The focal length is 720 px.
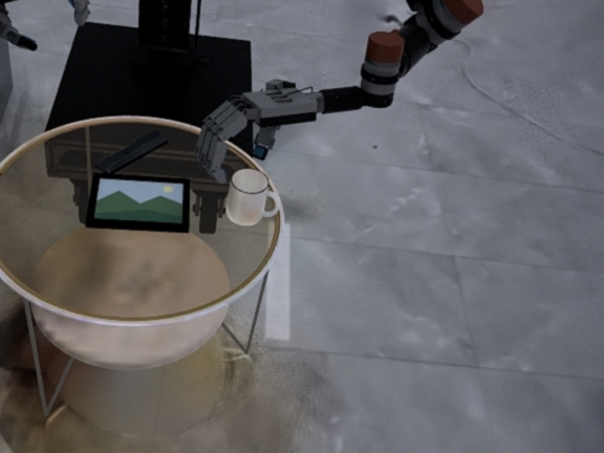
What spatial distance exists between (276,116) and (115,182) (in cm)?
41.1

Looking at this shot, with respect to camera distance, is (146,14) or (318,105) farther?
(146,14)

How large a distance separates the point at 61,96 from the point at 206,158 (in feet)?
2.381

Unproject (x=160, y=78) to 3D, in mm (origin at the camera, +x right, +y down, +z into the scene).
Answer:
(-392, -413, 1992)

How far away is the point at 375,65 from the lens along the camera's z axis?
1.363m

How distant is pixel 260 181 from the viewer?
1.492 meters

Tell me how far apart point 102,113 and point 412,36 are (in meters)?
0.825

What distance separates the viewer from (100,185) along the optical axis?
58.62 inches

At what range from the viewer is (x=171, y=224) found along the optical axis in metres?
1.438

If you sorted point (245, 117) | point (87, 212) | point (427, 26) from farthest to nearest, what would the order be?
1. point (427, 26)
2. point (87, 212)
3. point (245, 117)

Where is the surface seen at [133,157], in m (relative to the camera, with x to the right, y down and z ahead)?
(-0.369, -0.151, 1.570)

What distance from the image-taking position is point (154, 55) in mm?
2043

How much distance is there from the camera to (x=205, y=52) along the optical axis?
212.5 centimetres

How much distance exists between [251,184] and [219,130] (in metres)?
0.229

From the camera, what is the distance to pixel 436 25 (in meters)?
1.512

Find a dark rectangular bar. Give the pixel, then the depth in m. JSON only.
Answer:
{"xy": [138, 146], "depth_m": 1.585}

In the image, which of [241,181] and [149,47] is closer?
[241,181]

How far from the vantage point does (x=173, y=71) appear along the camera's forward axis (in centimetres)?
202.5

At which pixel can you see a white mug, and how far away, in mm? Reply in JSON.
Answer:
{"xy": [253, 198], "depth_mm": 1438}
